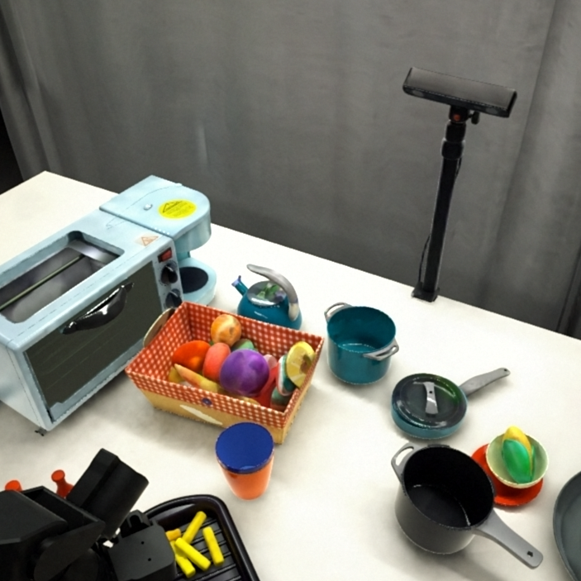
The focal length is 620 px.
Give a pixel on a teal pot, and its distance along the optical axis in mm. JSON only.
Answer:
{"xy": [352, 333], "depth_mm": 1085}

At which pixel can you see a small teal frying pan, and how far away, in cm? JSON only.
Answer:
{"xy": [403, 427], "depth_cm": 92.5}

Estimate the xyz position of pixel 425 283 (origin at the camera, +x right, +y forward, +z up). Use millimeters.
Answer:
(258, 1183, 14)

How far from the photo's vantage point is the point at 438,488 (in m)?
0.849

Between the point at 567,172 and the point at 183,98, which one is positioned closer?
the point at 567,172

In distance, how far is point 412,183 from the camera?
1641 millimetres

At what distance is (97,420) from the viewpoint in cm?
97.3

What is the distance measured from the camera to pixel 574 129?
4.106ft

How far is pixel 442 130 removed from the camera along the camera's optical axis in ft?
5.035

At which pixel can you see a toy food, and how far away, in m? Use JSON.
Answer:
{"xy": [523, 454], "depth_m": 0.834}

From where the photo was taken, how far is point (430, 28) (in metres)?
1.406

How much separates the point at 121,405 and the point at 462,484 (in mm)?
538

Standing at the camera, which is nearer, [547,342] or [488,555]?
[488,555]

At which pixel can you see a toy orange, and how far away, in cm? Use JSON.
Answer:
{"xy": [226, 330], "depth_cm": 97.3}

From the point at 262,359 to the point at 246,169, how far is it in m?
1.111

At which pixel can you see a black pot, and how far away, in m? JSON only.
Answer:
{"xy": [448, 481], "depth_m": 0.846}

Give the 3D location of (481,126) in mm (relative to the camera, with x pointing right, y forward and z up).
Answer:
(451, 1464, 386)

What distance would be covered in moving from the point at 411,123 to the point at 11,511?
133.1cm

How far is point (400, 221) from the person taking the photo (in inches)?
67.57

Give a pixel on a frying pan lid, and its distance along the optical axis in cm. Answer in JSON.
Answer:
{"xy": [437, 392], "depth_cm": 96.5}

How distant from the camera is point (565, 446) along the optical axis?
0.911 metres

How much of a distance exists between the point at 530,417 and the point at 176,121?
1452mm
